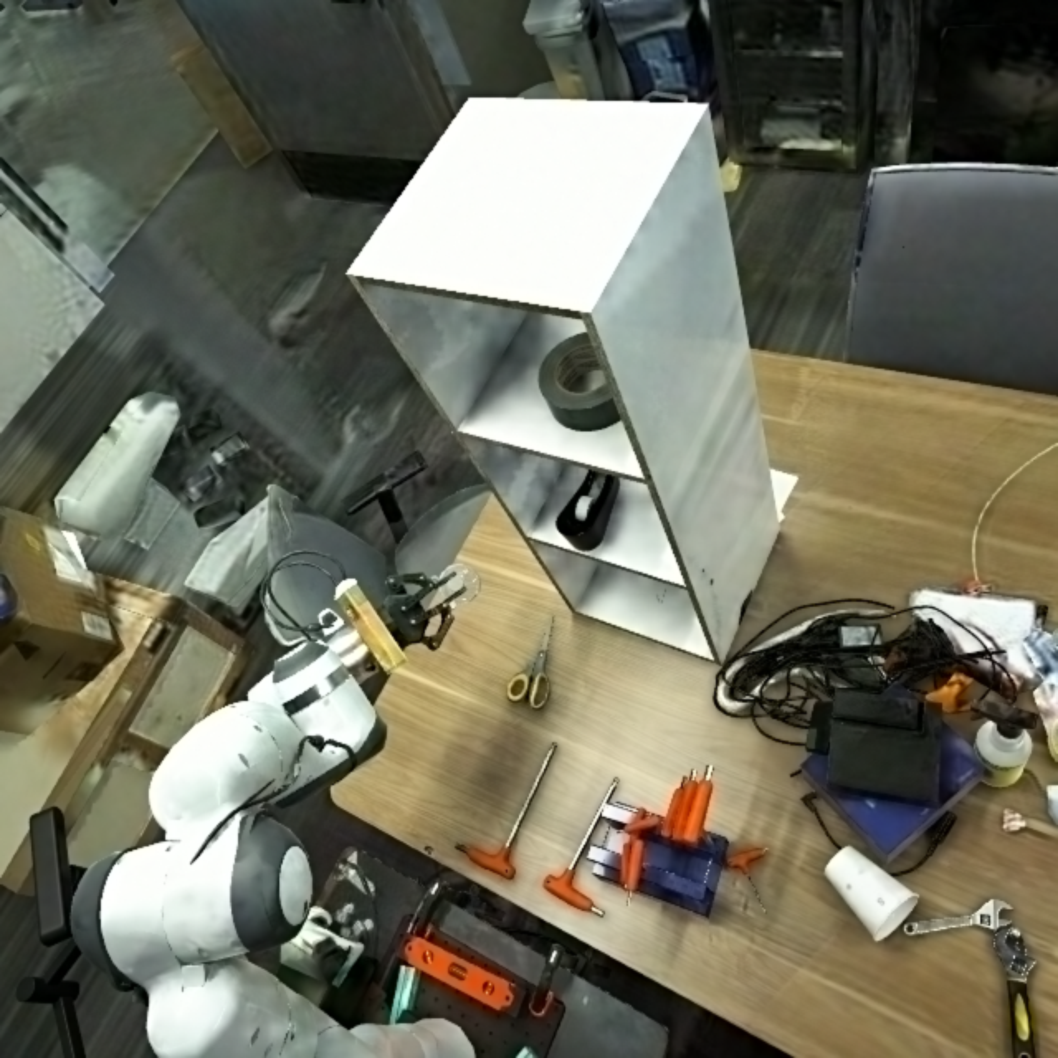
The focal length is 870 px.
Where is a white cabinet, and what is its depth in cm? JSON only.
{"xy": [576, 194], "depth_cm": 91.3}
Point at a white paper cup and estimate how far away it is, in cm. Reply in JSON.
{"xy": [870, 891], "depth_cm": 124.5}
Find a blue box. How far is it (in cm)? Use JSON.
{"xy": [903, 820], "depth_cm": 127.1}
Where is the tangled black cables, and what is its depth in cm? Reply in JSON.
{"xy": [830, 650], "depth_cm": 147.3}
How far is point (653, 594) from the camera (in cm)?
165.6
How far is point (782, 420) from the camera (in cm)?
177.4
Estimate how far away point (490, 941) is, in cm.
137.8
